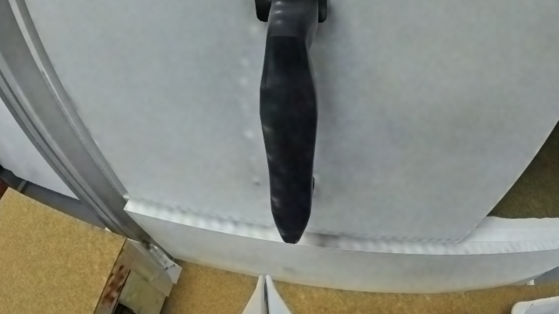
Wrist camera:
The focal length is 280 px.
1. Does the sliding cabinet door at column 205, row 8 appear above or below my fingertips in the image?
above
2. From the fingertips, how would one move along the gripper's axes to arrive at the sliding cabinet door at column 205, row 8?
left: 0.038 m, then up: 0.176 m, then forward: 0.011 m
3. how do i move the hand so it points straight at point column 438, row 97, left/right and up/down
right: 0.122 m, then up: 0.121 m
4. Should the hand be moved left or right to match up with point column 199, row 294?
left
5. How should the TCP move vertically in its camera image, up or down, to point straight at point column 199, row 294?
down
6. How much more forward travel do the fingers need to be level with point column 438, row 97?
0.012 m
